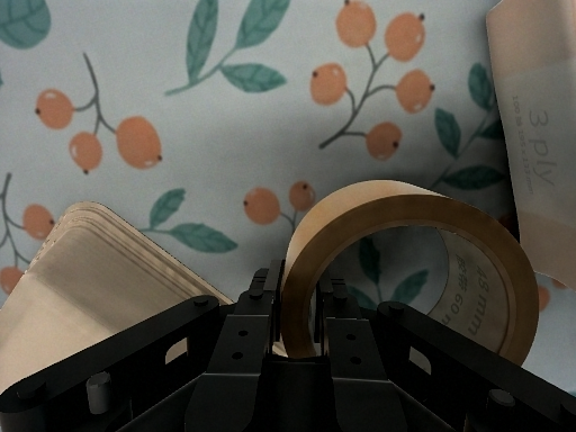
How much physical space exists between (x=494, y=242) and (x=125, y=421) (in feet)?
0.410

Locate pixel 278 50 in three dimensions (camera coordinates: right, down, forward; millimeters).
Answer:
(-5, -88, 168)

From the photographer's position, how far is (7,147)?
0.185m

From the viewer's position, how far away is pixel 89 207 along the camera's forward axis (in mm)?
188

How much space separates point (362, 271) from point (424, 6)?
0.146 metres

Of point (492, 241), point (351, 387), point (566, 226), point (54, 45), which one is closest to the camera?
point (351, 387)

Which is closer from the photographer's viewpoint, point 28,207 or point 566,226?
point 566,226

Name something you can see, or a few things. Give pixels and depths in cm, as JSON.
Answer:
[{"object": "yellow tape roll", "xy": [505, 291], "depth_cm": 11.8}]

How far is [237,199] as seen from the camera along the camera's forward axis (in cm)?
18.6

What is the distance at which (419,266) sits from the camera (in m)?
0.190

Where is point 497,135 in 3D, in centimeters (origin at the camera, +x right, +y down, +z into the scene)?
(11.5, -4.4, 17.2)

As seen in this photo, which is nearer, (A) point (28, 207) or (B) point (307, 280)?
(B) point (307, 280)

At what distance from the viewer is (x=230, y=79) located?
0.172 meters

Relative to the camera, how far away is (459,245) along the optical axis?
142 mm

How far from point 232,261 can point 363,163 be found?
0.321 ft

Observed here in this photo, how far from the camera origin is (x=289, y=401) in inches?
2.70

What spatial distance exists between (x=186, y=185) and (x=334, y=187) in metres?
0.087

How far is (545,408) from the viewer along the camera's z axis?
6.6cm
